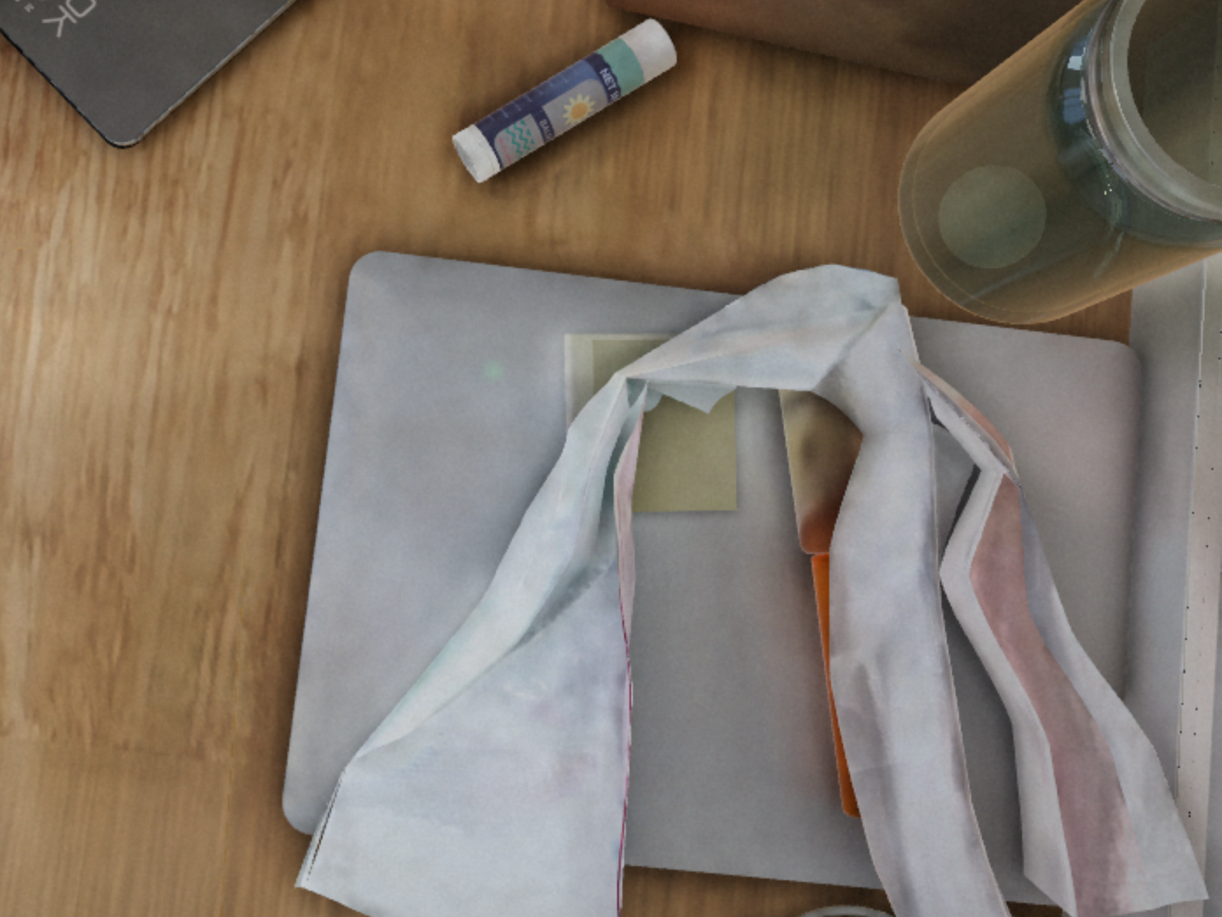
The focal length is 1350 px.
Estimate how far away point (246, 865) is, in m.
0.51
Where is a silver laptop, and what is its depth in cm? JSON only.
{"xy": [493, 360], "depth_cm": 51.7}
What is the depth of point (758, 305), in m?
0.52
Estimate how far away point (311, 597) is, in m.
0.50
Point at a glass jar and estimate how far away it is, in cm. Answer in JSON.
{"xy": [1084, 237], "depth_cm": 43.4}
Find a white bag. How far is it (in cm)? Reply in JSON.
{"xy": [495, 816], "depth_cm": 47.7}
